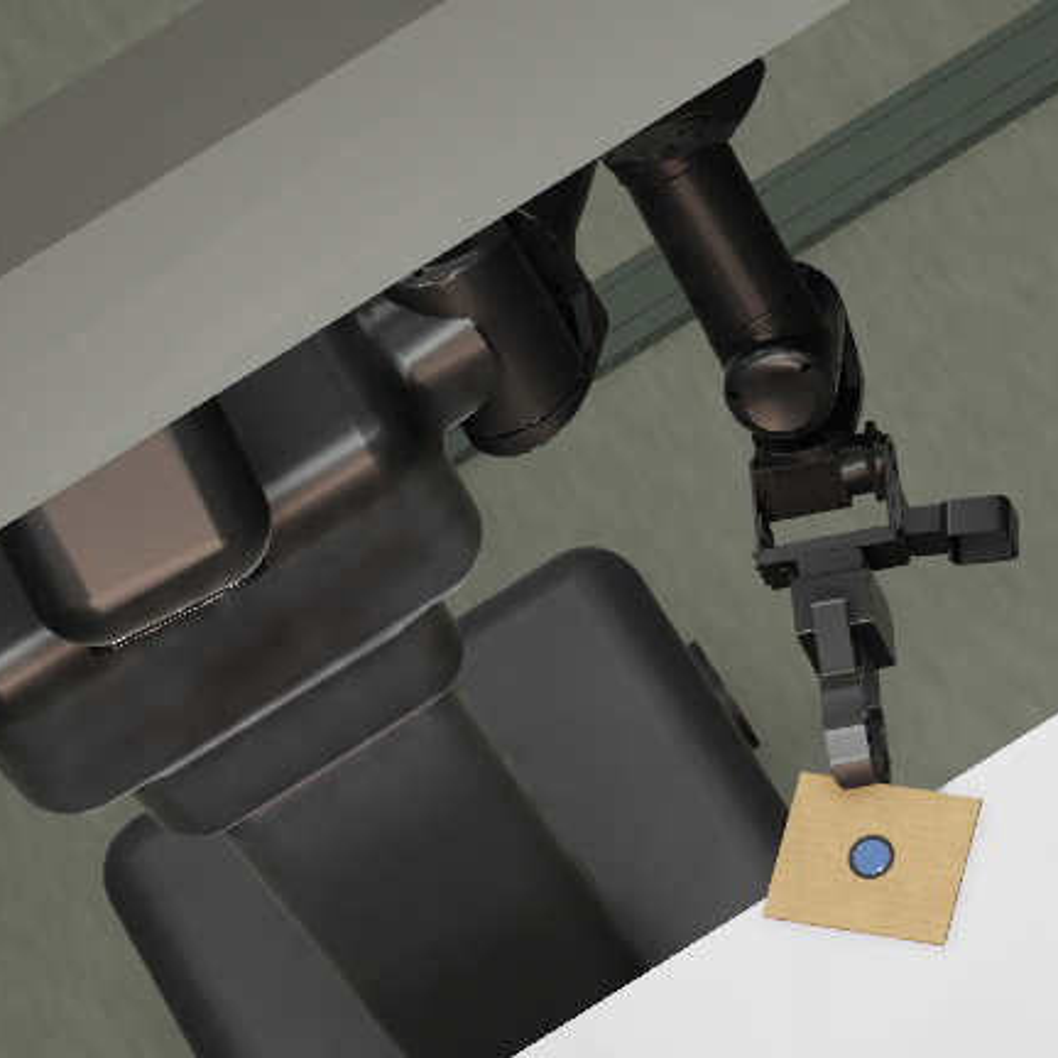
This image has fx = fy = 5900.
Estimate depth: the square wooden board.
Maybe 3.89 metres.
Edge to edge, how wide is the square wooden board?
It's about 0.13 metres across.
